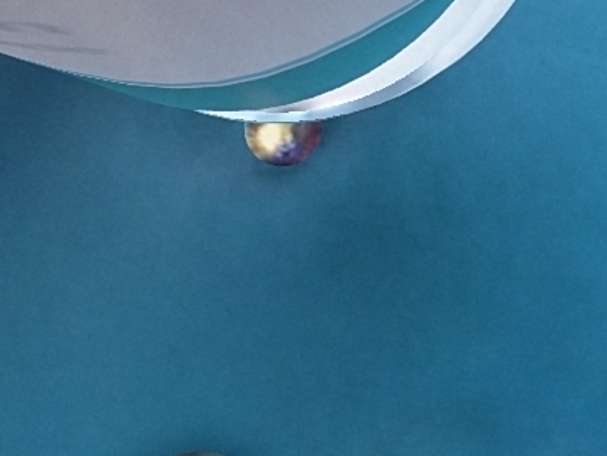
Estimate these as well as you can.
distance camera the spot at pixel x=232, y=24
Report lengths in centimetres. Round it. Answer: 3
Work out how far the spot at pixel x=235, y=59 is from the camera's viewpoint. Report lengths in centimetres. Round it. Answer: 4
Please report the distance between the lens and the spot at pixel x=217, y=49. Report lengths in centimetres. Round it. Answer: 4
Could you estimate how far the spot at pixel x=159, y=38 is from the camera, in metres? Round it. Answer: 0.03
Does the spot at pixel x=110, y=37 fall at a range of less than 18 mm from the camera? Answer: nope
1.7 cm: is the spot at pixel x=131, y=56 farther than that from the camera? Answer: yep
